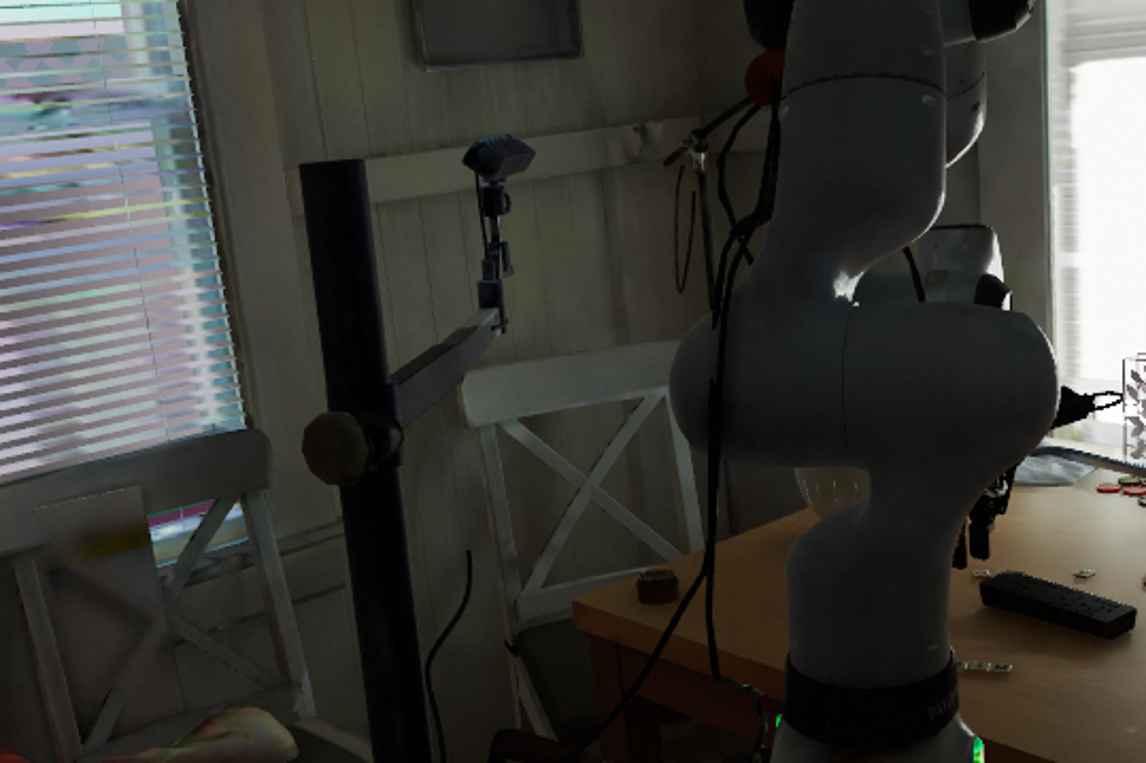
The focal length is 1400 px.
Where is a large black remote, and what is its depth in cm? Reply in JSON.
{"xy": [1087, 608], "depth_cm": 143.1}
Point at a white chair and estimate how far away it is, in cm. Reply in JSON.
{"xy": [543, 653], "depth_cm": 215.8}
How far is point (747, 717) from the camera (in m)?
1.50
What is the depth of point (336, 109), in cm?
215.5
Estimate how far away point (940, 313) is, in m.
0.88
